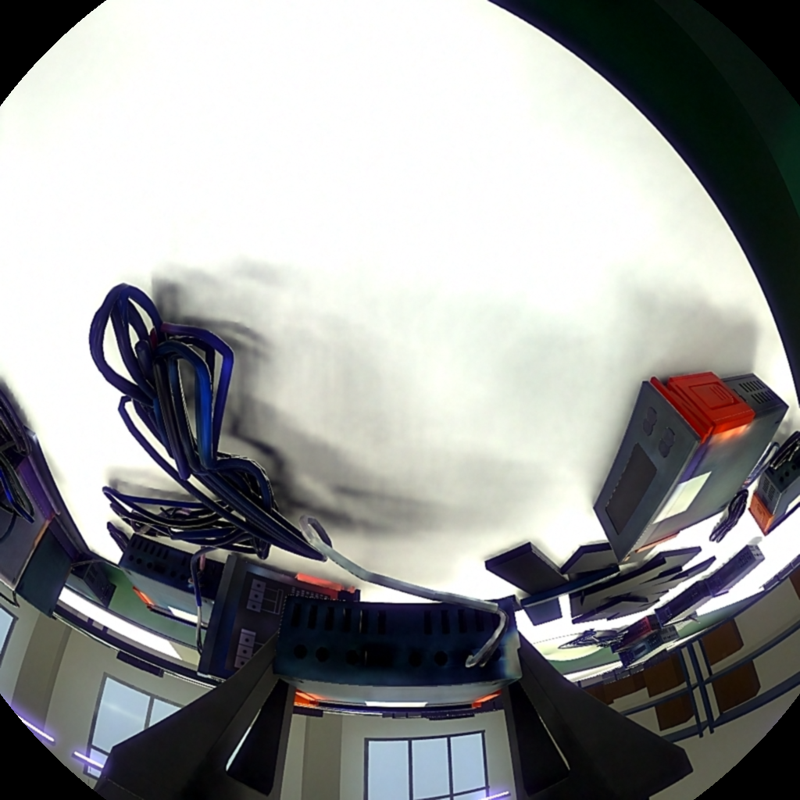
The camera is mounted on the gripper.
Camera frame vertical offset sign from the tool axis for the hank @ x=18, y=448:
up
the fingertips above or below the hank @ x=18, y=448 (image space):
below
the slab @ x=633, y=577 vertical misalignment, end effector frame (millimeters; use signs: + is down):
81
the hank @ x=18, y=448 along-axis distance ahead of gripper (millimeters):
26
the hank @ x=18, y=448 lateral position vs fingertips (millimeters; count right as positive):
-223
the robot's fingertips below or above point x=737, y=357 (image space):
below
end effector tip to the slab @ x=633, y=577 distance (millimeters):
211
